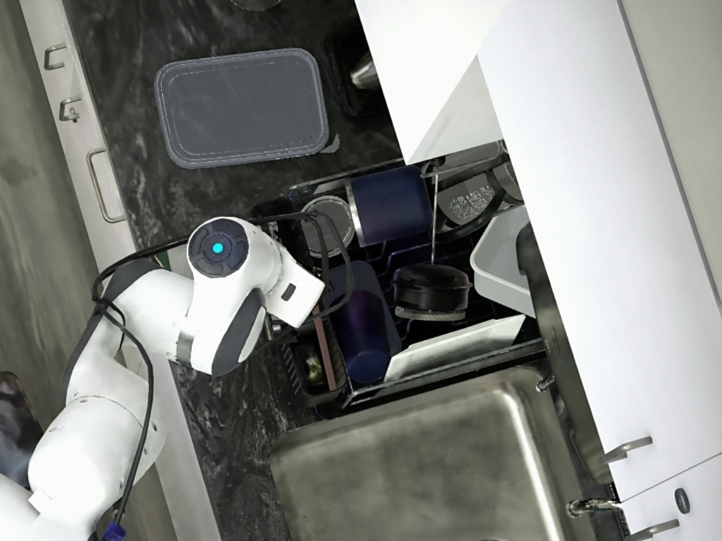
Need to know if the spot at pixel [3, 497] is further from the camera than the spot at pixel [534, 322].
no

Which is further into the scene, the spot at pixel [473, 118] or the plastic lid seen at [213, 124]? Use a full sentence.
Comparing how far the spot at pixel [473, 118] and the plastic lid seen at [213, 124] are from the camera, the farther is the plastic lid seen at [213, 124].

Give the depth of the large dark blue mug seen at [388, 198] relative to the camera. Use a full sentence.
The camera sees the large dark blue mug seen at [388, 198] at a depth of 11.2 ft.

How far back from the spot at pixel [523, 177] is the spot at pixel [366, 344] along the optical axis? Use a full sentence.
Along the optical axis, the spot at pixel [366, 344] is offset behind the spot at pixel [523, 177] by 2.5 ft.

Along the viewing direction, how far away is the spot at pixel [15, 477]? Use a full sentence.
The z-distance from the camera to the spot at pixel [15, 477] is 11.6 ft.

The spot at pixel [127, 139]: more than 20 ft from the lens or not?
no

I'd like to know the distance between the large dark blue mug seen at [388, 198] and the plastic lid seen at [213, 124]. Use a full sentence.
Between the large dark blue mug seen at [388, 198] and the plastic lid seen at [213, 124], the distance is 1.1 ft.

